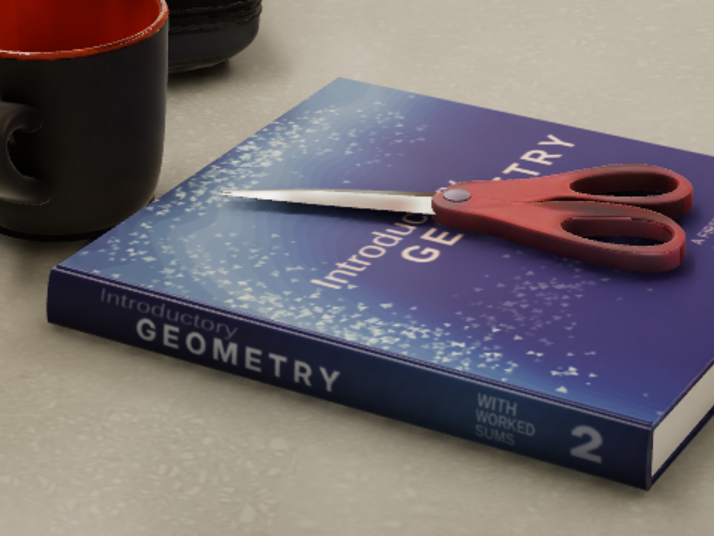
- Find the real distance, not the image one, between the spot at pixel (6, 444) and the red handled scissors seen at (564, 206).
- roughly 226mm
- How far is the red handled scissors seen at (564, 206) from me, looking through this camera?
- Its depth is about 915mm.
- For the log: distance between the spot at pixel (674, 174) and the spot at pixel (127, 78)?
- I'd say 209mm.
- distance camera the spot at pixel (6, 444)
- That's 829mm.
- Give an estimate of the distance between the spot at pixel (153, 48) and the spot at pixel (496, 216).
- 147mm or so.
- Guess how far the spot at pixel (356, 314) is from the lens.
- It's roughly 859mm from the lens.
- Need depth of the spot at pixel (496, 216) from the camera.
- About 908mm from the camera.
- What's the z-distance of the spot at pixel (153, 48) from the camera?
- I'd estimate 944mm.
